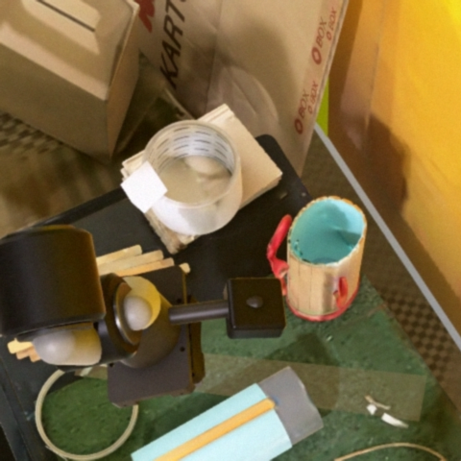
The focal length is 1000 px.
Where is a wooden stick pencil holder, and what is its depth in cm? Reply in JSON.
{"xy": [334, 274], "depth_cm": 89.2}
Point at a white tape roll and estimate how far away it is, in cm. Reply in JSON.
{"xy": [197, 222], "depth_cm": 97.7}
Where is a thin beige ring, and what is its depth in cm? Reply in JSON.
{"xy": [103, 453], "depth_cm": 92.4}
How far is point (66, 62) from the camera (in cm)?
121.0
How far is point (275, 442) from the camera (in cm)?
88.3
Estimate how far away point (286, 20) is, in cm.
102.6
